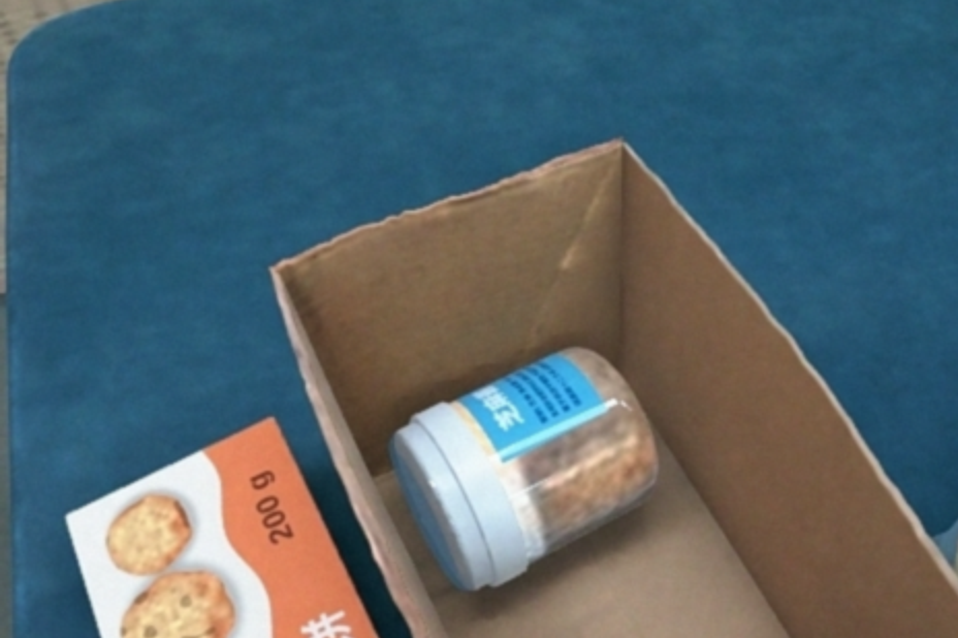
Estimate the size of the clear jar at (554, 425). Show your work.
Real size ≈ 6.9 cm
Opposite edges: (526, 367), (604, 524)
Size in pixels = √((604 − 526)² + (524 − 367)²) = 175 px
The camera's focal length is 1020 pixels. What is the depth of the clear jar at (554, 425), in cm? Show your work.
Distance = focal length × real size ÷ size in pixels = 1020 × 6.9 ÷ 175 = 40.2 cm
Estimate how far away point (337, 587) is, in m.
0.380
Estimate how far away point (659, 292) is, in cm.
39.7
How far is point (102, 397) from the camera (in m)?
0.487
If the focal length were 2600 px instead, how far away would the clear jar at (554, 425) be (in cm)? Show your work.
Distance = focal length × real size ÷ size in pixels = 2600 × 6.9 ÷ 175 = 102.5 cm
